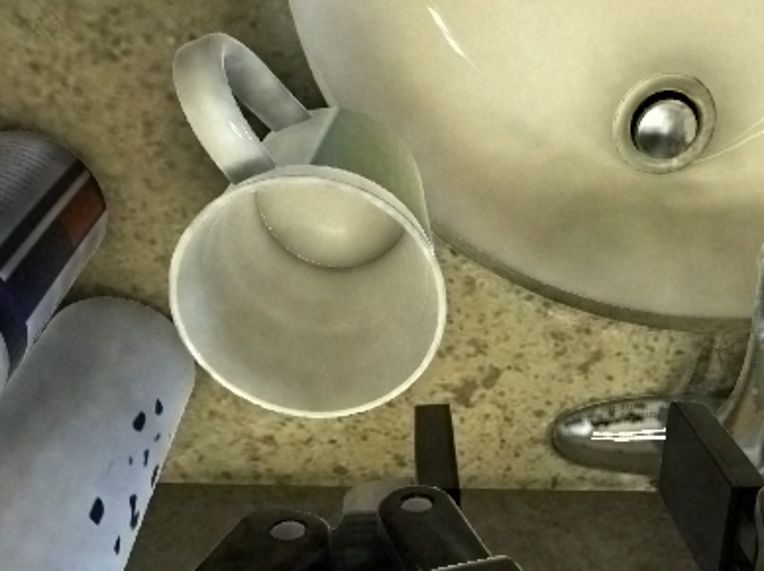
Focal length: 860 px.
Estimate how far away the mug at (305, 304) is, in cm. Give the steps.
Physical size ≈ 12.1 cm
Endpoints: (303, 415), (311, 110)
Size in pixels = √((311 - 303)² + (415 - 110)²) = 305 px
Distance = focal length × physical size / size in pixels = 860 × 12.1 / 305 = 34.1 cm
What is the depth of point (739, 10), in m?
0.487
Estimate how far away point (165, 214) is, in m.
0.381
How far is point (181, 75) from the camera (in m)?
0.261
